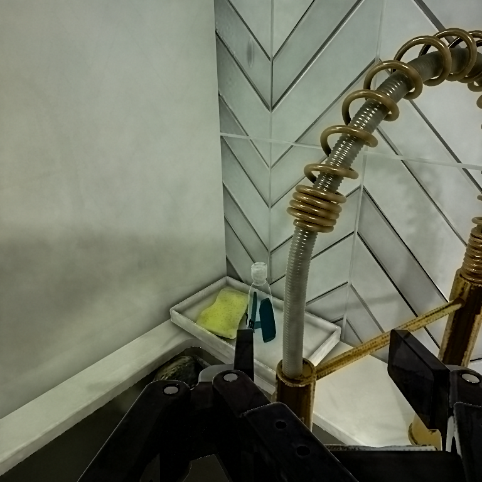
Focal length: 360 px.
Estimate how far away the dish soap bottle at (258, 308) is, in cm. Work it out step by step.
True size ≈ 12.6 cm
Edges: (252, 264), (263, 342)
Apparent size = sqrt((263 - 252)^2 + (342 - 264)^2) = 79 px
Distance from the camera = focal length * true size / apparent size = 360 * 12.6 / 79 = 57.4 cm
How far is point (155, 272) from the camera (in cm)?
58.7
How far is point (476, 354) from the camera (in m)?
0.445
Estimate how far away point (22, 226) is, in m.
0.419
